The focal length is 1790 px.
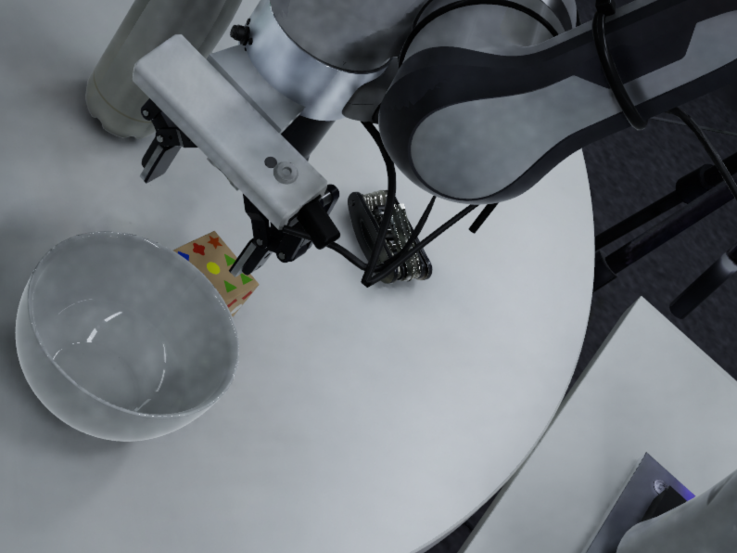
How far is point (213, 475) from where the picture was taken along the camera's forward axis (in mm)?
1254

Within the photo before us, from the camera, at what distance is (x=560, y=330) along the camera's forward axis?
5.070ft

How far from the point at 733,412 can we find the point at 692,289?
390 mm

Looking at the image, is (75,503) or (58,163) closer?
(75,503)

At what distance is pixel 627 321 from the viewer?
5.269 feet

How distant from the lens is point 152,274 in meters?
1.255

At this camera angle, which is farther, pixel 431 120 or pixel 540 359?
pixel 540 359

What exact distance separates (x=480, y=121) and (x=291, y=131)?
0.189m

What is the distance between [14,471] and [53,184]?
26.1 cm

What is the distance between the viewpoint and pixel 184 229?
138.5 cm

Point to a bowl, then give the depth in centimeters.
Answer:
(156, 346), 126.9 centimeters

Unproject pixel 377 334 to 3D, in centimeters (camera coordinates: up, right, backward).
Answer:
(-4.6, 0.7, -142.5)

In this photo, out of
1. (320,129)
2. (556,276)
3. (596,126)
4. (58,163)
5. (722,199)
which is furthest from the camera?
(722,199)

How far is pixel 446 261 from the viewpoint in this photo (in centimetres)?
152.3

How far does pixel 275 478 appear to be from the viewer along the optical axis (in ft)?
4.205

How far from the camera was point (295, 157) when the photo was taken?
3.560 ft

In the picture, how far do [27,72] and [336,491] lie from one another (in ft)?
1.346

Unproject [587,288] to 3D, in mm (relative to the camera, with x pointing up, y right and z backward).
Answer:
(-10, 196, -1601)
